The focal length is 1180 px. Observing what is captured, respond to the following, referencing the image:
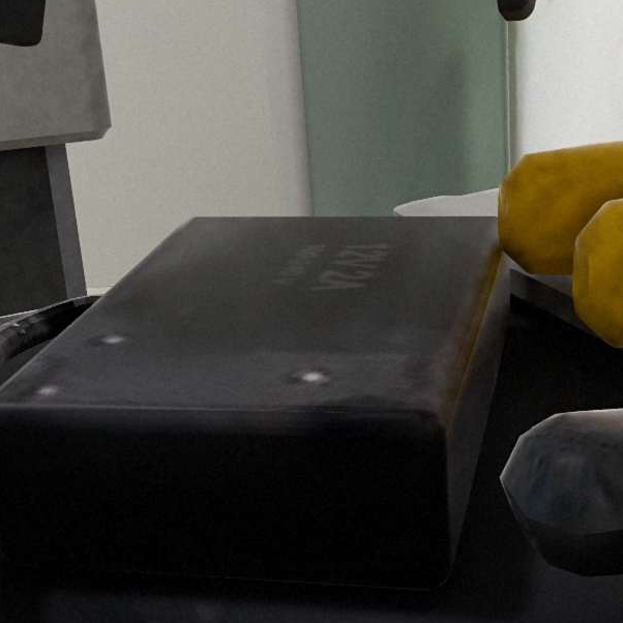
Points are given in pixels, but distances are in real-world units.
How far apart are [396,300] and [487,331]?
0.046 feet

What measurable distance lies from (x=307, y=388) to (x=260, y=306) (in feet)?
0.107

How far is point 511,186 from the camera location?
0.594ft

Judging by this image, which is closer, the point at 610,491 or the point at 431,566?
the point at 610,491

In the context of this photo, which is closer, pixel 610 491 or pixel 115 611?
pixel 610 491

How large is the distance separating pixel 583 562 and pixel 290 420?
45mm

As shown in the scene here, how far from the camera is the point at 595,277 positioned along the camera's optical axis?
14.7 centimetres

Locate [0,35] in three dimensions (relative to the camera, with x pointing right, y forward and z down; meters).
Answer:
(-0.041, 0.157, -0.036)

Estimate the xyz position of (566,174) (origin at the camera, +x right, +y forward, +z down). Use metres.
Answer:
(0.038, 0.179, -0.021)

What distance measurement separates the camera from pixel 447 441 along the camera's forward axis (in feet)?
0.397

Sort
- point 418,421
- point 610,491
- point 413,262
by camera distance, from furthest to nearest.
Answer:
point 413,262, point 418,421, point 610,491

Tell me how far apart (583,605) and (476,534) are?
0.063 ft

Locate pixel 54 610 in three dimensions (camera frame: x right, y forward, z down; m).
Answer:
(-0.029, 0.131, 0.033)

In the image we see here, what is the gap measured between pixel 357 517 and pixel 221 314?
0.043 metres

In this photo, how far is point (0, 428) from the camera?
130 millimetres

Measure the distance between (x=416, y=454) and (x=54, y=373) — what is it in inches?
1.81

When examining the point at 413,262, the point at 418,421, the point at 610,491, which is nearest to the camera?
the point at 610,491

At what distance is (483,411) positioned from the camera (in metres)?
0.157

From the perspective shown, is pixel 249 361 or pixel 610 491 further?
pixel 249 361

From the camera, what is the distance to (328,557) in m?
0.126

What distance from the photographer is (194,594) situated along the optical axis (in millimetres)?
132

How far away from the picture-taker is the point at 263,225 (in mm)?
207

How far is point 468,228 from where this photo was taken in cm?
19.4
